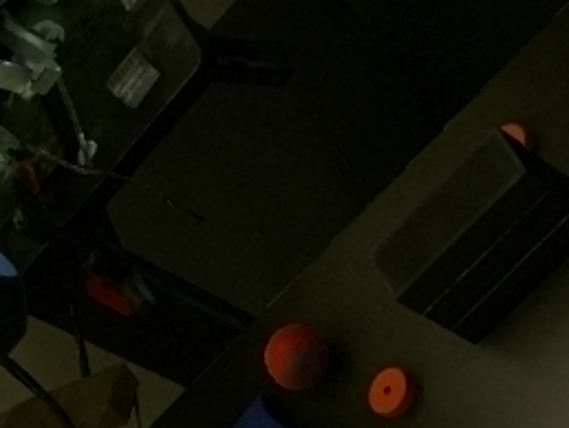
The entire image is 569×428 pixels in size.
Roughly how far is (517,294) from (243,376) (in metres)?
0.272

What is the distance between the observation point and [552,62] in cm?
138.9

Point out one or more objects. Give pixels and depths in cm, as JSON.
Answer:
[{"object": "red ball", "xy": [285, 362], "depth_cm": 139.7}, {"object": "dark grey block", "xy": [510, 193], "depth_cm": 124.4}]

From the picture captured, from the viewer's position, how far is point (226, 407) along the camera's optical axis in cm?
148.7

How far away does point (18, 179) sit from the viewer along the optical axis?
1579 millimetres

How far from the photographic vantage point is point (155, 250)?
2.461m

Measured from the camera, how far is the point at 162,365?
1.865 m

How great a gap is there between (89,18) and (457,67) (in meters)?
0.985

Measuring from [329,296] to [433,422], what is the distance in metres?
0.166

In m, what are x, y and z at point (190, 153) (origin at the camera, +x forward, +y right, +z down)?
(2.491, -0.123, -0.080)

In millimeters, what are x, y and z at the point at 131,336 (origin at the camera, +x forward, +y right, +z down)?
(1827, -148, 118)

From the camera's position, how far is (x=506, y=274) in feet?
4.240

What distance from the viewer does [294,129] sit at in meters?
2.362

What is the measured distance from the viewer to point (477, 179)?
1.264m

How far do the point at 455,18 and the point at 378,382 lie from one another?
4.276 ft
